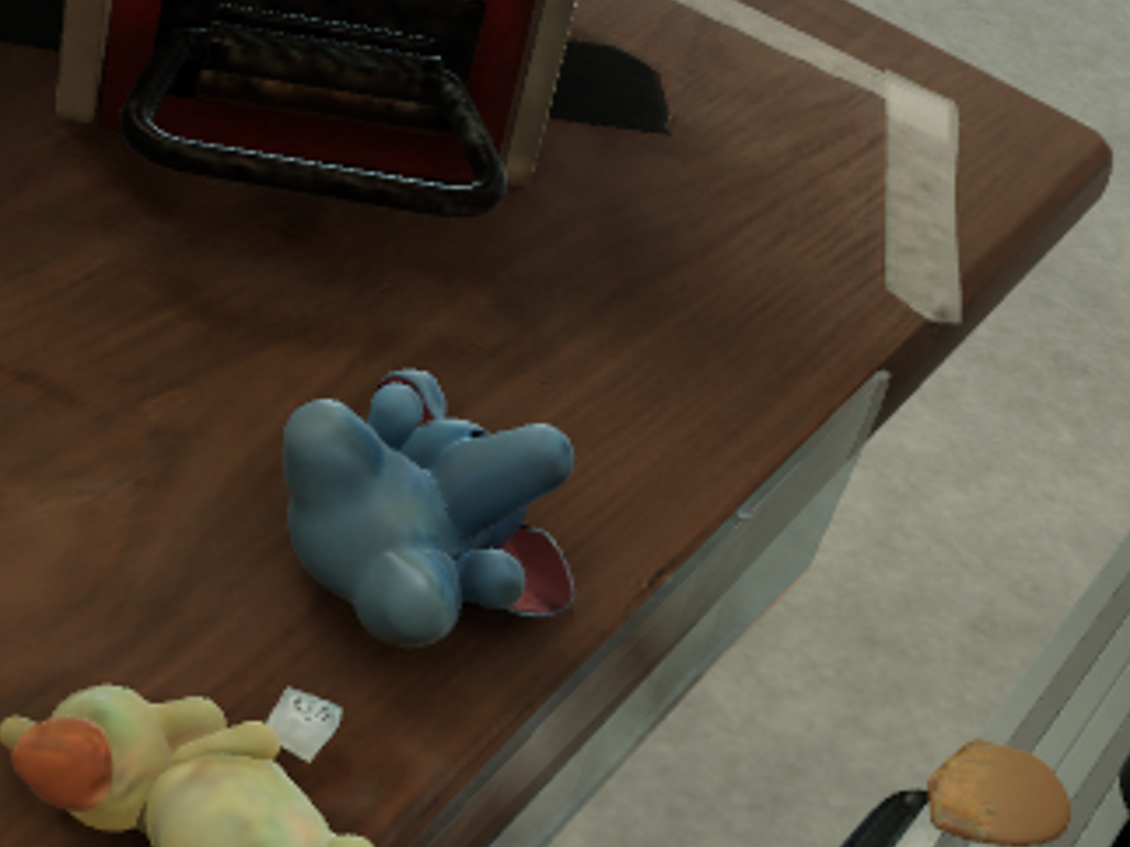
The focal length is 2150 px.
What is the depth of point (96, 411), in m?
0.513
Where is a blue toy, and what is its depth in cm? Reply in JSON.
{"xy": [369, 512], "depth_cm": 46.5}
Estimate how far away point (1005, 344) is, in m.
1.836
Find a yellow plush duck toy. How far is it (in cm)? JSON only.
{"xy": [152, 785], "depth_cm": 41.4}
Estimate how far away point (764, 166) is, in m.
0.676
